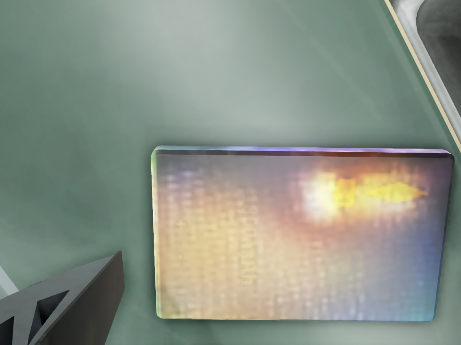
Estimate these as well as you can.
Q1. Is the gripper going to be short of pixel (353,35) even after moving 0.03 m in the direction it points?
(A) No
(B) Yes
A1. (A) No

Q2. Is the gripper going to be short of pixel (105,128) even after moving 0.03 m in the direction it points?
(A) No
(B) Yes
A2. (A) No

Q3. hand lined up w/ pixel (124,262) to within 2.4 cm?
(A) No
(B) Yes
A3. (A) No

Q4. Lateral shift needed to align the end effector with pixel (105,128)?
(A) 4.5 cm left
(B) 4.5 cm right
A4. (A) 4.5 cm left

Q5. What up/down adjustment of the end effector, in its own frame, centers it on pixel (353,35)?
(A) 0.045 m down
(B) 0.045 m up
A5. (B) 0.045 m up

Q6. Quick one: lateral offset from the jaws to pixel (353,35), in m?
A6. 0.012 m right

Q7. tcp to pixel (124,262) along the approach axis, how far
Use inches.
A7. 0.4 in

